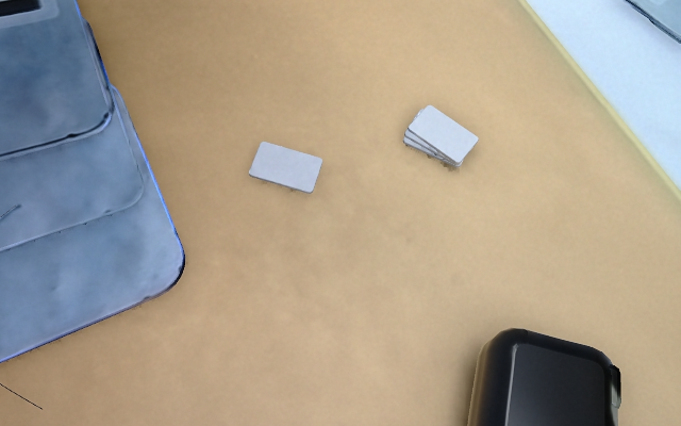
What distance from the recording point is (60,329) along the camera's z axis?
246 millimetres

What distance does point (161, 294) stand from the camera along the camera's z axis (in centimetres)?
25.8

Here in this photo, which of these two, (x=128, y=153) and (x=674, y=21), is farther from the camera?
(x=674, y=21)

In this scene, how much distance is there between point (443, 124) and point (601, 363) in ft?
0.458

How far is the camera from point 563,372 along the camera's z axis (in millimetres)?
234

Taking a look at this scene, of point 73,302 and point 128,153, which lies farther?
point 128,153

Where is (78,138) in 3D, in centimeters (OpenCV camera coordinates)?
(-12.7, -3.6, 28.4)

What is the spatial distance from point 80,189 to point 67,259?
35 mm

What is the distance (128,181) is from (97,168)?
0.054ft

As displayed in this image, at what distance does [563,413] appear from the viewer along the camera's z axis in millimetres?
226

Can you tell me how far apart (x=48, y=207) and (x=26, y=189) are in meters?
0.014

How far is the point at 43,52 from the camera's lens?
0.303m

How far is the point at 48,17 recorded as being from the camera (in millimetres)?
315

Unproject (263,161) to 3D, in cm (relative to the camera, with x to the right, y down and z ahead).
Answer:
(-3.8, -2.6, 29.2)

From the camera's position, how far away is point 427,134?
1.001 ft

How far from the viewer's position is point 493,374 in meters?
0.234

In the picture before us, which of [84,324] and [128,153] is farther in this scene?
[128,153]

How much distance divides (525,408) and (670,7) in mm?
295

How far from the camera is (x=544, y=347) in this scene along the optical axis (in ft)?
0.780

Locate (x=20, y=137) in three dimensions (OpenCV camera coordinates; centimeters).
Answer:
(-15.2, -3.6, 27.9)

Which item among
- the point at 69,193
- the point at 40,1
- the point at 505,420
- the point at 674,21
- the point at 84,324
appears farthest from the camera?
the point at 674,21

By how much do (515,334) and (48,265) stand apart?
0.202 meters

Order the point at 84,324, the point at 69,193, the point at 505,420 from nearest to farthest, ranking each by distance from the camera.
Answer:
the point at 505,420 → the point at 84,324 → the point at 69,193
